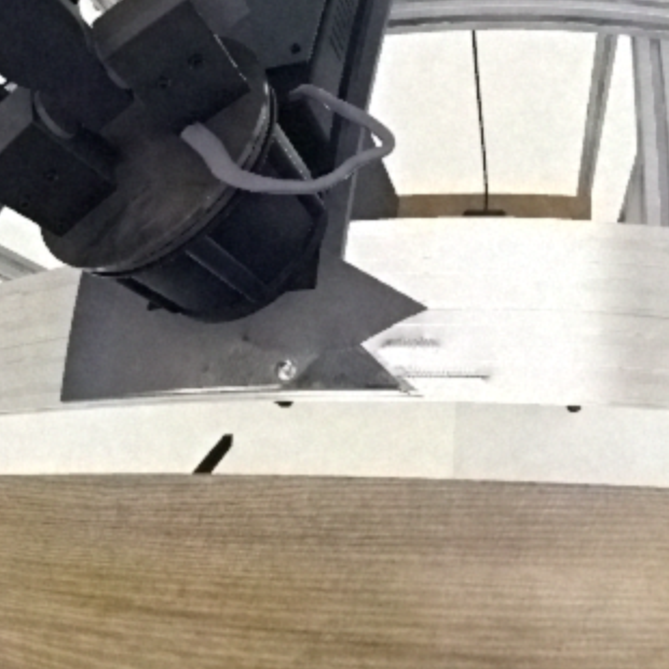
The range from the camera to the spot at [447, 624] is 20.9 cm.
The distance from the camera to the spot at [350, 124] is 28.2 cm.
In terms of distance to the camera, between the spot at [547, 611] and the spot at [165, 657] the larger belongs to the spot at [165, 657].
The distance from the camera to the spot at [659, 516] comes out to 19.5 cm.
Looking at the spot at [3, 186] and the spot at [508, 592], the camera sits closer to the spot at [3, 186].
